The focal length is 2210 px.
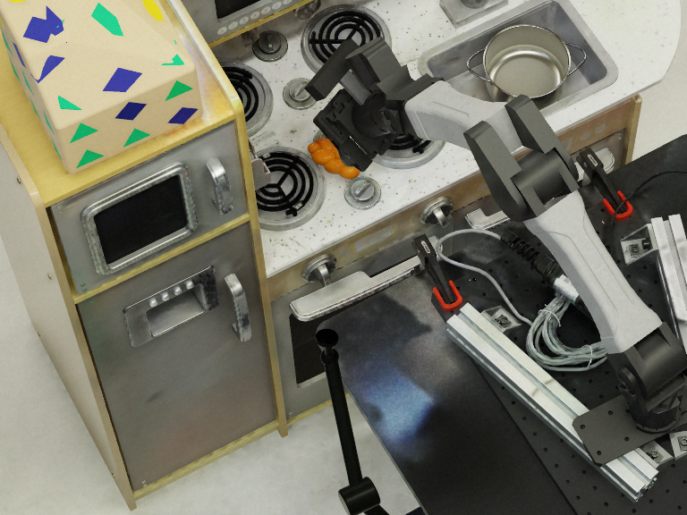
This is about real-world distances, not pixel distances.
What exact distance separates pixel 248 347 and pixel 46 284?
38.3cm

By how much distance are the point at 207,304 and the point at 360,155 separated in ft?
1.001

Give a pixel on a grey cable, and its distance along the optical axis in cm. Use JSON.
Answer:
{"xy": [571, 358], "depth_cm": 282.8}

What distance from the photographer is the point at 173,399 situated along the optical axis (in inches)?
129.43

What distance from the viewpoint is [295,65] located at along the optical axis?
325.2 cm

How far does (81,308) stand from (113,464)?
1.841 feet

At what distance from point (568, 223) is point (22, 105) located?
2.239 feet

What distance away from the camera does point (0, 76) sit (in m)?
2.735

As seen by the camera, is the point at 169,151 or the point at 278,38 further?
the point at 278,38

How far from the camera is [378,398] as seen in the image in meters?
2.850

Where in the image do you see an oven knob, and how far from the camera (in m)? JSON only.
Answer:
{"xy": [440, 215], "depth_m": 3.169}

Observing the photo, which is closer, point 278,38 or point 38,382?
point 278,38

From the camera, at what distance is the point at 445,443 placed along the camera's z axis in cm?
281.8

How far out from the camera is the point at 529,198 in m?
2.627

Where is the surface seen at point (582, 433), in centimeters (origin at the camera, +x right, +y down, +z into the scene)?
(29.8, 21.9, 275.6)

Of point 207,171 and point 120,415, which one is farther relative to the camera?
point 120,415

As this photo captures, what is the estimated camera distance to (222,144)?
2.749m

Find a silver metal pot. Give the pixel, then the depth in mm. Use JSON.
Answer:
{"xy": [530, 60], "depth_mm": 3320}

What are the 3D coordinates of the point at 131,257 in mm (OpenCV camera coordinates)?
(-273, 1, 2852)

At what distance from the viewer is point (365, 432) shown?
3593 mm
